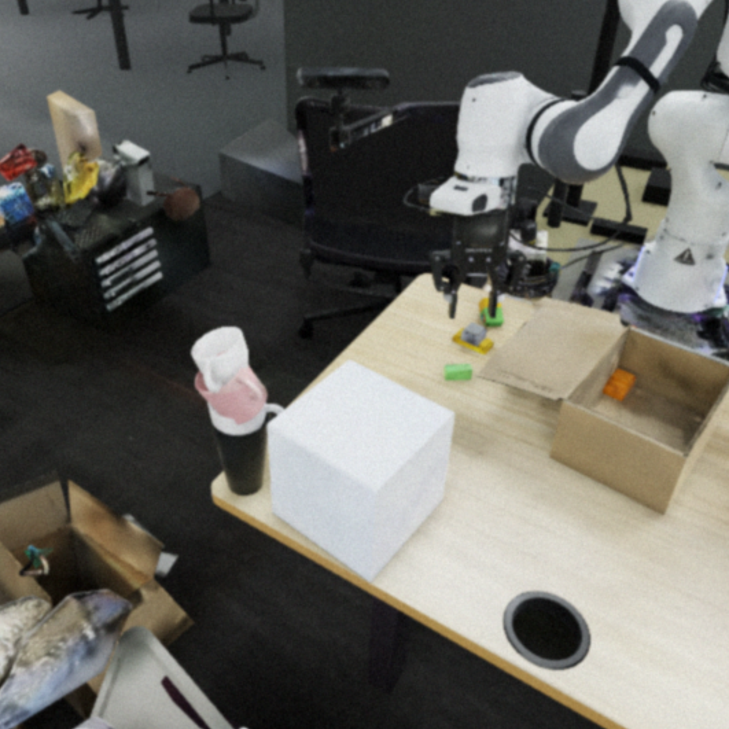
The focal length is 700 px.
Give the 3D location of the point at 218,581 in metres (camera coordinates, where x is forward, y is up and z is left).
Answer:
(1.844, -0.558, 0.380)

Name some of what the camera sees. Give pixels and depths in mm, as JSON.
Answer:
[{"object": "cardboard box", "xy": [645, 464], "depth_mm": 947}, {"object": "white cube", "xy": [372, 433], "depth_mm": 838}, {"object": "white mug", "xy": [218, 338], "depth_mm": 855}, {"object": "black tumbler", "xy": [235, 456], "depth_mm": 902}]

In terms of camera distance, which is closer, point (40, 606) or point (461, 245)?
point (461, 245)

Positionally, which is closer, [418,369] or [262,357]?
[418,369]

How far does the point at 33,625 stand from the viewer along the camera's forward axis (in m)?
1.263

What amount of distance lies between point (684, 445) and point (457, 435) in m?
0.325

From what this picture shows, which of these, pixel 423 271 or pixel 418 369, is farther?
pixel 423 271

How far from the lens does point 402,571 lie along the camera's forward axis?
88.7cm

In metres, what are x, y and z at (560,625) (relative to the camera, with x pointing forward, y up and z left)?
(1.807, -0.628, -0.471)

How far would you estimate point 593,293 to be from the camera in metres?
1.485

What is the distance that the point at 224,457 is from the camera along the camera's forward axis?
91.5 cm

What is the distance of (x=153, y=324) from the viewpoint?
2.694 metres

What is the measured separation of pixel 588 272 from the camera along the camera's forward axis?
1.502 meters

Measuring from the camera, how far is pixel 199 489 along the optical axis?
81.64 inches

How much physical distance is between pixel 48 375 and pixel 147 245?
607 mm

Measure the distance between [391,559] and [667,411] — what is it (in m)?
0.517

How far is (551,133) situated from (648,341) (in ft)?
1.283

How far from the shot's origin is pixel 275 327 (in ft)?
8.886
